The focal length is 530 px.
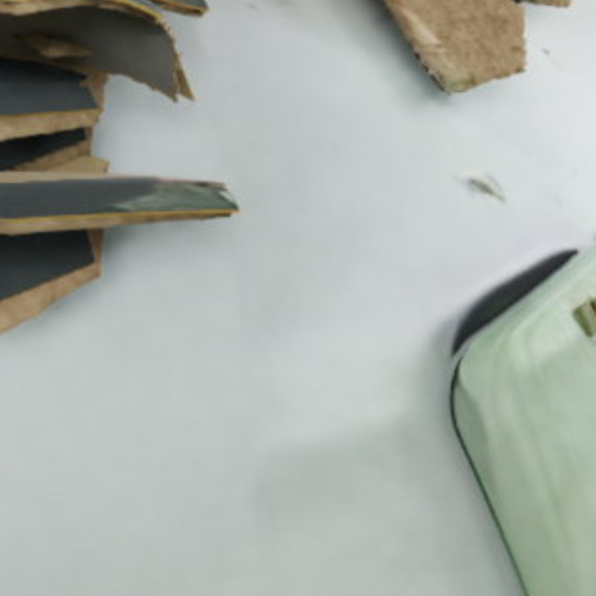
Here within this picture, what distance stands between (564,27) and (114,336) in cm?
64.8

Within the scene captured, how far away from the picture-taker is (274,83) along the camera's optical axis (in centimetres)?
37.9

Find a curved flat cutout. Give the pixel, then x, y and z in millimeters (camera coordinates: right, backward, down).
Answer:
(55,93), at (-135, -258, -112)

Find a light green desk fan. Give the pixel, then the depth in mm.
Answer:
(589, 519), 281 mm

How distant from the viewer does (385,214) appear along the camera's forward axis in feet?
1.22

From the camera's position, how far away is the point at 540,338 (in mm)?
315

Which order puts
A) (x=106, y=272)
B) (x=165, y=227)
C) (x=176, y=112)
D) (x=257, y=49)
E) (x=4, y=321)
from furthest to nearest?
(x=257, y=49), (x=176, y=112), (x=165, y=227), (x=106, y=272), (x=4, y=321)

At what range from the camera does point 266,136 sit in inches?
14.19

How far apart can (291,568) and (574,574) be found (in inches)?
6.92

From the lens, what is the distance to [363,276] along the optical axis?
350 mm

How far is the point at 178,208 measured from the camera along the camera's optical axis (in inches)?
9.18

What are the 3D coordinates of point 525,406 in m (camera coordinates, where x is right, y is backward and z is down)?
(0.135, -0.296, 0.069)

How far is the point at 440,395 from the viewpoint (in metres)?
0.34

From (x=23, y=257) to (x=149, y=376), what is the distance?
0.09 metres

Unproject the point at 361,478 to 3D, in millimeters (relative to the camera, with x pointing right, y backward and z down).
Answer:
(41, -308, 108)

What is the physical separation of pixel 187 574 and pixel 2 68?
1.014ft

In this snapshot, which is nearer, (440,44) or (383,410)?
(383,410)

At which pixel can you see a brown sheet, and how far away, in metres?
[463,48], 0.402 metres

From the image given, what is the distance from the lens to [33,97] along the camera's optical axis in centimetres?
24.4

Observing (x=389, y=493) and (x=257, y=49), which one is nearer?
(x=389, y=493)
